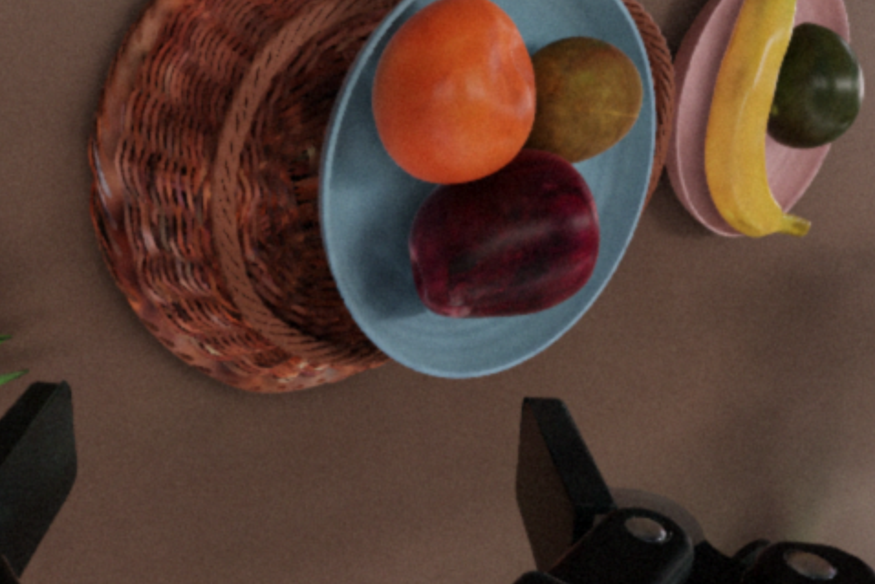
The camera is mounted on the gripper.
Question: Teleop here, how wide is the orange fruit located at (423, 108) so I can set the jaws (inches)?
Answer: 2.8 in

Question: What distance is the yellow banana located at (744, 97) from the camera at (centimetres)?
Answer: 55.8 cm

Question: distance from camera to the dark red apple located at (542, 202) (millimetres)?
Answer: 335 mm

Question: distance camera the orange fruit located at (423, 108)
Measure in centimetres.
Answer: 31.1 cm

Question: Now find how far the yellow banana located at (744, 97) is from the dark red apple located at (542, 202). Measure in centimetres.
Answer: 31.1 cm

